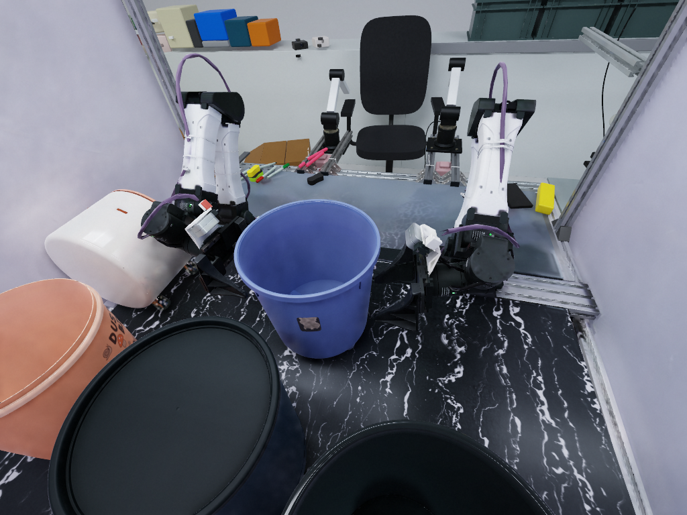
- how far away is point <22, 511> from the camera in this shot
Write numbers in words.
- four hundred eighty millimetres
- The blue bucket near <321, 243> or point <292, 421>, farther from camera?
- the blue bucket near <321, 243>
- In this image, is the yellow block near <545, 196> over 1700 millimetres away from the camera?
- no
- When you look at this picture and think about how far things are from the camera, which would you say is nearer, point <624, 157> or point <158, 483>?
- point <158, 483>
